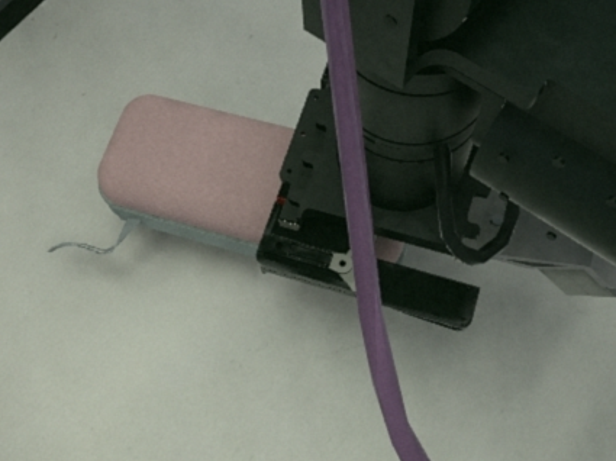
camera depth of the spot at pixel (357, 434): 420 millimetres.
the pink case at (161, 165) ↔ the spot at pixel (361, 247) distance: 245 millimetres.
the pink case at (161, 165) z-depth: 402 millimetres.
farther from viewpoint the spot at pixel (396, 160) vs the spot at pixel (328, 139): The spot at pixel (328, 139).
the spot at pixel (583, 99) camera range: 201 millimetres.
